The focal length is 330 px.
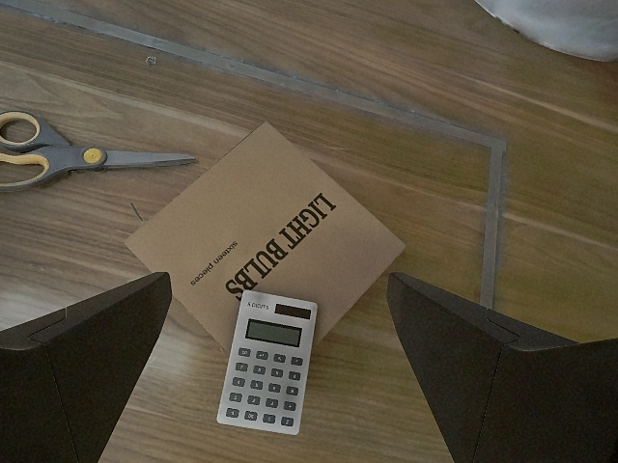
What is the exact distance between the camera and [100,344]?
0.07m

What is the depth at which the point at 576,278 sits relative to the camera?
1.324ft

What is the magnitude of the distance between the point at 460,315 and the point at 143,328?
0.266 feet

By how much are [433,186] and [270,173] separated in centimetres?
21.8

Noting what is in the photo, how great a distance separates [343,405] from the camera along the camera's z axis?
1.033 ft

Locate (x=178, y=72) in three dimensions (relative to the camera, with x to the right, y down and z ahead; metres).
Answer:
(-0.148, -0.179, 0.363)

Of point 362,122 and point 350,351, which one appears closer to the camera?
point 350,351

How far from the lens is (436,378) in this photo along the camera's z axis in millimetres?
84

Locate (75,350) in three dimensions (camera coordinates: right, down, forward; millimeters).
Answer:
(-48, 24, 64)

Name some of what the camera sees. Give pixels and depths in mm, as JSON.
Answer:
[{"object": "cardboard packing box", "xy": [303, 222], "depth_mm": 257}, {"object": "white calculator", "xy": [274, 386], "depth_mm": 219}]

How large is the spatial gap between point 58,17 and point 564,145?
2.058ft

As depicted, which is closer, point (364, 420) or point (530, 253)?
point (364, 420)

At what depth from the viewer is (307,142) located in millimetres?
375

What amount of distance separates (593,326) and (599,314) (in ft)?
0.05

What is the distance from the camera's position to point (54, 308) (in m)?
0.28

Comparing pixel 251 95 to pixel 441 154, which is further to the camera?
pixel 441 154

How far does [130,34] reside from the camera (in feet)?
1.19

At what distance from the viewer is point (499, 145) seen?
42.9cm
